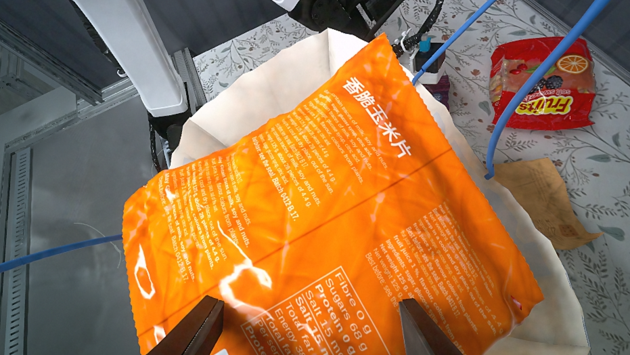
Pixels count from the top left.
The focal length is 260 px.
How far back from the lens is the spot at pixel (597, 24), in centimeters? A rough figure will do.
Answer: The camera is 50 cm from the spot at pixel (597, 24).
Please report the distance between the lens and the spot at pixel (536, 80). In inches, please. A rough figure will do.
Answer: Its depth is about 4 in.
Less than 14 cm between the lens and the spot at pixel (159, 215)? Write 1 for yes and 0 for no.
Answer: 1
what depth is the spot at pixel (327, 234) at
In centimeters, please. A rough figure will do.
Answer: Close to 8 cm.
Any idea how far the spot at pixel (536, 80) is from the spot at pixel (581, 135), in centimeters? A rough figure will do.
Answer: Somewhere around 51 cm.
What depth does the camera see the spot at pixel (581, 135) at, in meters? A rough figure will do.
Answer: Somewhere near 0.44 m.
